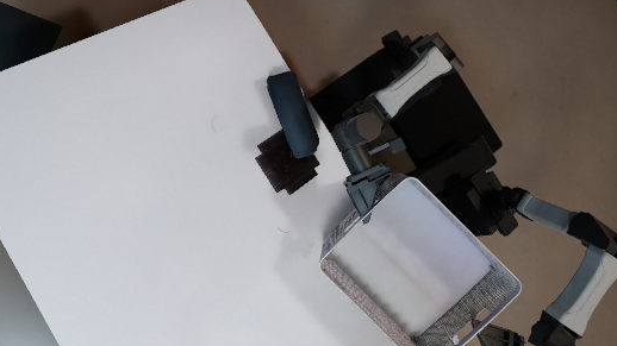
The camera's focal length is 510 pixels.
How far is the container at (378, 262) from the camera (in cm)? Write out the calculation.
Physical size: about 28.6 cm
Edges: (369, 319), (463, 224)
Size in pixels = sqrt((463 - 369)^2 + (319 - 224)^2) = 134 px
Depth = focal length * physical size / size in pixels = 510 * 28.6 / 134 = 108.9 cm
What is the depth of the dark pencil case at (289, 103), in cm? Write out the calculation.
Physical size: about 21.2 cm
Edges: (278, 73), (308, 155)
Size in pixels = sqrt((308 - 278)^2 + (155 - 73)^2) = 87 px
Depth = focal length * physical size / size in pixels = 510 * 21.2 / 87 = 124.3 cm
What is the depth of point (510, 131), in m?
2.611
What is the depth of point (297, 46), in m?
2.280
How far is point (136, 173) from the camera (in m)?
1.098
